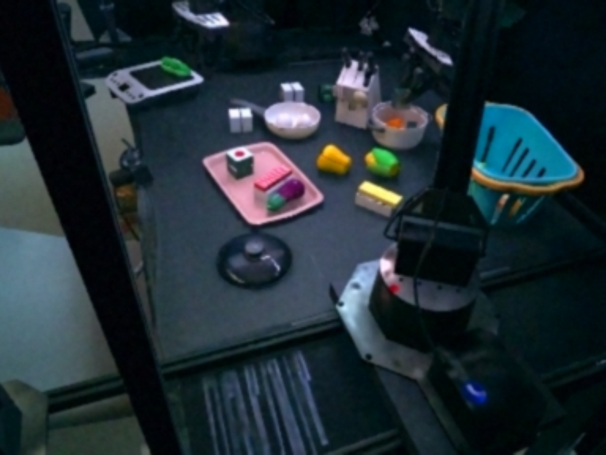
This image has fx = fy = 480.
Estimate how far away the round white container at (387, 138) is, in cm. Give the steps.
True size: about 12.1 cm
Edges: (374, 110), (421, 139)
Size in the image = sqrt((421 - 374)^2 + (139 - 110)^2) = 55 px
Distance from the camera = focal length * true size / size in the image = 480 * 12.1 / 55 = 105.6 cm
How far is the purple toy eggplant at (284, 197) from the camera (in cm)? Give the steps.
True size: about 7.6 cm
Edges: (270, 210), (302, 181)
Size in the image = sqrt((302 - 270)^2 + (210 - 181)^2) = 43 px
Distance from the camera = focal length * true size / size in the image = 480 * 7.6 / 43 = 84.8 cm
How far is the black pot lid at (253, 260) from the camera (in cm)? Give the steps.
True size: about 11.6 cm
Edges: (216, 260), (293, 260)
Size in the image = 293 - 216 = 77 px
Distance from the camera = focal length * true size / size in the image = 480 * 11.6 / 77 = 72.3 cm
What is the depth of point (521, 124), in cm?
91.2
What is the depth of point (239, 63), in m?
1.203
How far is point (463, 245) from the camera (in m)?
0.534
